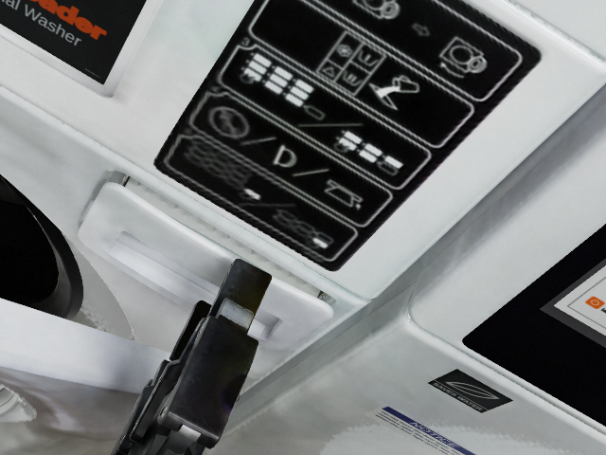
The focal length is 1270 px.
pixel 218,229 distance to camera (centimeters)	67.5
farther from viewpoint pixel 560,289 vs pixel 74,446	pixel 74,446
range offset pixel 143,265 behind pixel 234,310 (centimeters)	11.1
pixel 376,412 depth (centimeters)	78.4
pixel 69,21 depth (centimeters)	57.2
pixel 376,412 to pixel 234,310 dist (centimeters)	20.2
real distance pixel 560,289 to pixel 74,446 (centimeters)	43.5
